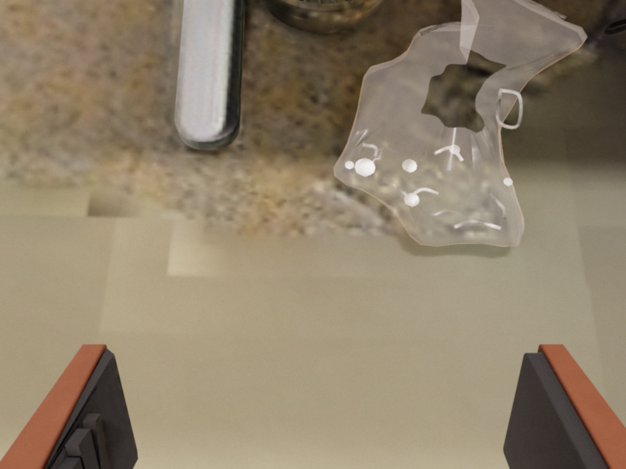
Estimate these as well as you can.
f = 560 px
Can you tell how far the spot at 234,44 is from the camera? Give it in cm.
65.1 centimetres

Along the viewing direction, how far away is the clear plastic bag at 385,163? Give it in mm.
591 millimetres

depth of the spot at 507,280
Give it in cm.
59.8 centimetres

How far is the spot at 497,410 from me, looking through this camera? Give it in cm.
55.1 centimetres

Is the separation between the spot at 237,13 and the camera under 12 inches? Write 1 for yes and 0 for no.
0

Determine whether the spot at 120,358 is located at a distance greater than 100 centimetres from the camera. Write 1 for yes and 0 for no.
0

